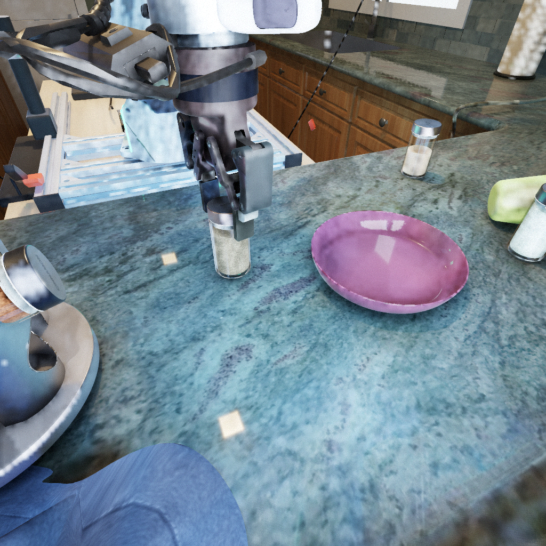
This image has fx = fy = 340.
Q1. What distance separates the purple plate at <408, 282> from the camera (centimeters)? Leave out the unit.
A1. 40.7

Q2. Q: distance between the spot at <287, 333> and the purple plate at <408, 282> (centimeters)? Leave out the unit.
A2. 16.4

Q3. What is the distance between the camera and the spice jar at <423, 153> (centimeters)? Leave out the unit.
A3. 58.5

